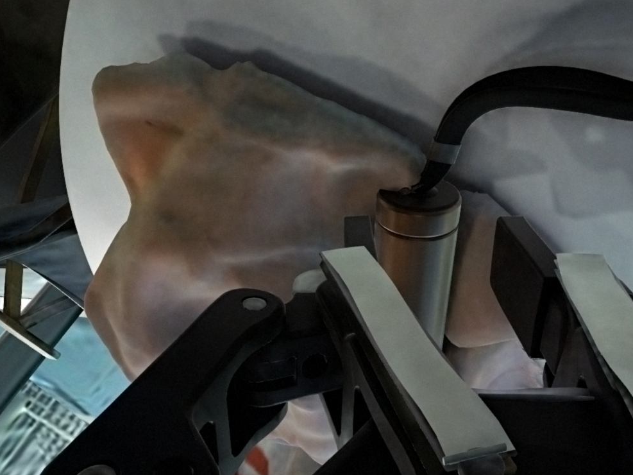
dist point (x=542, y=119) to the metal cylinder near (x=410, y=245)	5 cm.
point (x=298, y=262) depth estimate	19 cm.
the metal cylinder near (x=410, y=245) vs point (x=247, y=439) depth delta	7 cm.
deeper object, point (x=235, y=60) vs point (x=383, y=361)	Point (x=235, y=60).
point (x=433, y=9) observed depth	16 cm.
